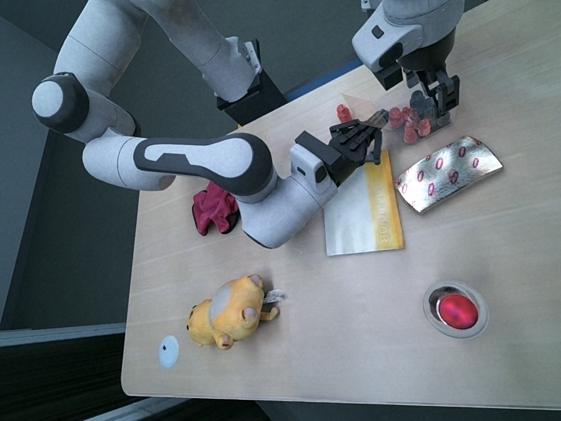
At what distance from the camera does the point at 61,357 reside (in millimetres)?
898

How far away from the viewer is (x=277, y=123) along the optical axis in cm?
72.6

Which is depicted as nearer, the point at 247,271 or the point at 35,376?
the point at 247,271

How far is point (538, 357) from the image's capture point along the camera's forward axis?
0.361 metres

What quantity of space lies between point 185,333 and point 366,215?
547mm

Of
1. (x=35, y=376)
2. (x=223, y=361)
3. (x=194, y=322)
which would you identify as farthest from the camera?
(x=35, y=376)

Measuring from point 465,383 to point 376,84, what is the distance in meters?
0.595

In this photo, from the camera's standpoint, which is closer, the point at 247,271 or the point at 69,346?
the point at 247,271

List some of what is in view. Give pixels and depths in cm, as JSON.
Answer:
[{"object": "clear box", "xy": [400, 101], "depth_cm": 47.5}, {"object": "yellow plush toy", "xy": [239, 307], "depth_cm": 51.2}]

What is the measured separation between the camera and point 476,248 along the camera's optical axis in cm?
42.9

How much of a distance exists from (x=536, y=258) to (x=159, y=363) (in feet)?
2.760

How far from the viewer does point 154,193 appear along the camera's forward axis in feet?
3.042

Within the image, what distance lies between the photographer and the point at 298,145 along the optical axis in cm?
43.7

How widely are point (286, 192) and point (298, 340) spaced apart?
30.6cm

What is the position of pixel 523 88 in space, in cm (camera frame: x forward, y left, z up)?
(45.9, -42.9, 21.5)

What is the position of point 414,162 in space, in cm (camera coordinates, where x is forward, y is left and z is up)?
(51.5, -26.6, 9.4)

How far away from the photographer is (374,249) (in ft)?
1.635

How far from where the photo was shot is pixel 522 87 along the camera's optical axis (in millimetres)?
460
